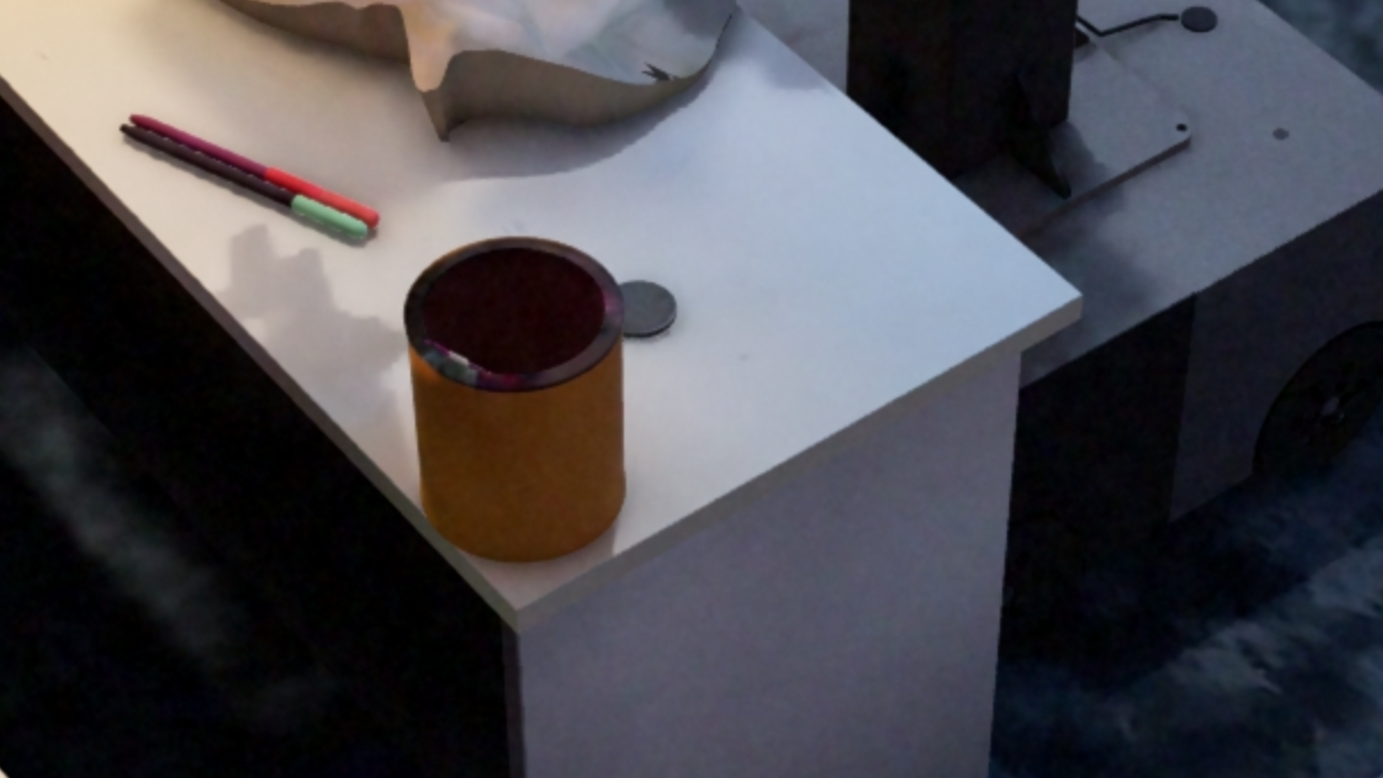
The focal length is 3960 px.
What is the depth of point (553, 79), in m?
2.195
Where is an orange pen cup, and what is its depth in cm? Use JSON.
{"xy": [556, 478], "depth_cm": 196.5}
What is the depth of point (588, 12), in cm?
224.4
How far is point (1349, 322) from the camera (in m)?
2.971
